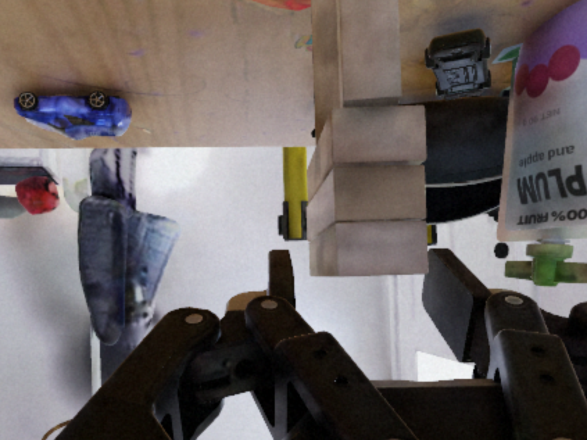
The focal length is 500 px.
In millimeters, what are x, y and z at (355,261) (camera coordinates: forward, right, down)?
(133, 16, 12)

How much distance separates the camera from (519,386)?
8.7 cm

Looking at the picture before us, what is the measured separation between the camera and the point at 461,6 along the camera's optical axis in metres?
0.241

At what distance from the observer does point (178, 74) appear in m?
0.297

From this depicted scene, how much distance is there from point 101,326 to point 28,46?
6.160 ft

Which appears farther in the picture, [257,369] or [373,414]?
[257,369]

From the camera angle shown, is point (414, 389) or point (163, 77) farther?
point (163, 77)

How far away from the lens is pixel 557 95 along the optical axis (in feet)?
0.807

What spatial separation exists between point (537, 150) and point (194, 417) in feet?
0.713

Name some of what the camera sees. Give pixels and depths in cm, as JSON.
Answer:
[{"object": "short wooden building plank", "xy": [333, 200], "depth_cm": 13.5}, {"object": "support wooden plank", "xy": [375, 24], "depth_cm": 13.1}, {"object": "horizontal wooden building plank", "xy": [372, 145], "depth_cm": 13.2}]

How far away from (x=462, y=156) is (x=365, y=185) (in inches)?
8.75

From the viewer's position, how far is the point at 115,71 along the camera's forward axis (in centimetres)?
28.9

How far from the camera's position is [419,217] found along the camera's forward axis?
0.135 metres

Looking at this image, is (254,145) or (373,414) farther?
(254,145)

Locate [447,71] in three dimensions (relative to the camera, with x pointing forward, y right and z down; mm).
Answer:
(266, 77, -74)

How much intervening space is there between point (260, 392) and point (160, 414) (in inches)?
1.48

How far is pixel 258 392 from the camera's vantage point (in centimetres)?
12.4

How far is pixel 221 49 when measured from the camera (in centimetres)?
26.9
